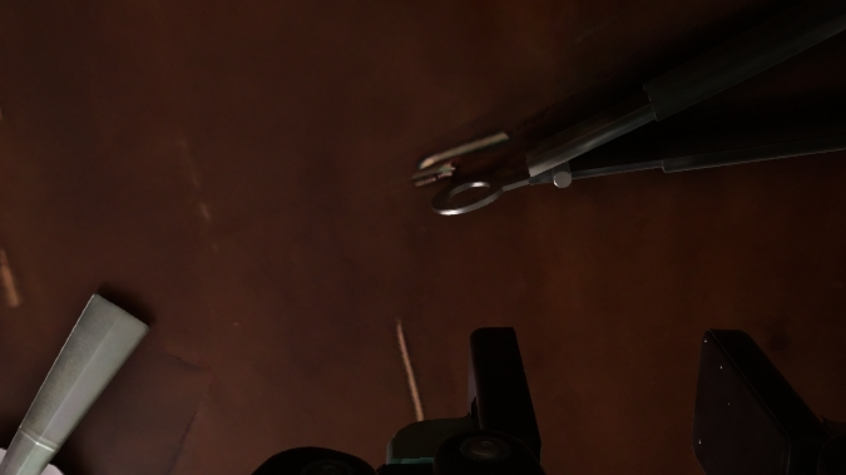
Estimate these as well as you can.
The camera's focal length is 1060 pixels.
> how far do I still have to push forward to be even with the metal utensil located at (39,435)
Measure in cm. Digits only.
15.6
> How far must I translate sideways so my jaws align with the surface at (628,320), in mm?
39 to the right
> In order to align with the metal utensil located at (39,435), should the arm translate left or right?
left
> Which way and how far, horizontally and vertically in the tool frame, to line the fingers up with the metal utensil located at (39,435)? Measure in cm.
15.0 to the left and 9.7 down
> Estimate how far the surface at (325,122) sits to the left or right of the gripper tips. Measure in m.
0.054 to the left
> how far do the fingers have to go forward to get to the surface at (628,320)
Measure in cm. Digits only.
14.8
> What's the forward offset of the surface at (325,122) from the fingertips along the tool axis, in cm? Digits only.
14.7
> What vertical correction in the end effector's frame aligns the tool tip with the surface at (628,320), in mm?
51 down
